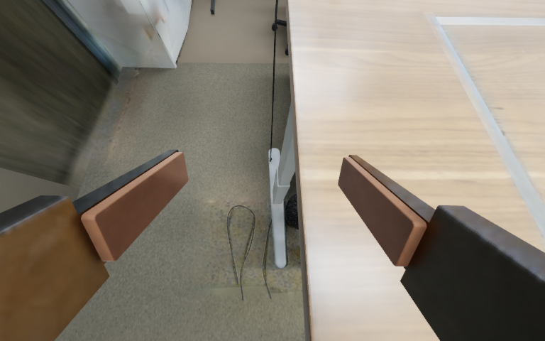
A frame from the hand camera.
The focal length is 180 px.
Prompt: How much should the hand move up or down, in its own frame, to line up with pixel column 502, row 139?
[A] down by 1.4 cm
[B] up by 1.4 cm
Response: A

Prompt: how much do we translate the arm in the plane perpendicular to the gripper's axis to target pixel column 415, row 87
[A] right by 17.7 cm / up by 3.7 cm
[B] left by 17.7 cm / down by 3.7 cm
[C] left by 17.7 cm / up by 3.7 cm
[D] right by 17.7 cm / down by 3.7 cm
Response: A

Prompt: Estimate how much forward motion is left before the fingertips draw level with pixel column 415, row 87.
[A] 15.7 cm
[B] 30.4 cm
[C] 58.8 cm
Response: A

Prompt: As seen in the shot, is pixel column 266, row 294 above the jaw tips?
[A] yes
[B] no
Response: B

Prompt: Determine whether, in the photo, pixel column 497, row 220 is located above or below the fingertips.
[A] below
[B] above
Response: A

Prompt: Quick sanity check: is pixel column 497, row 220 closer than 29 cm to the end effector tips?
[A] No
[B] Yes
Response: B

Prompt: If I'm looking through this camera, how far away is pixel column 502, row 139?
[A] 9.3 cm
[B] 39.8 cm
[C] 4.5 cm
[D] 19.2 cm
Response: D

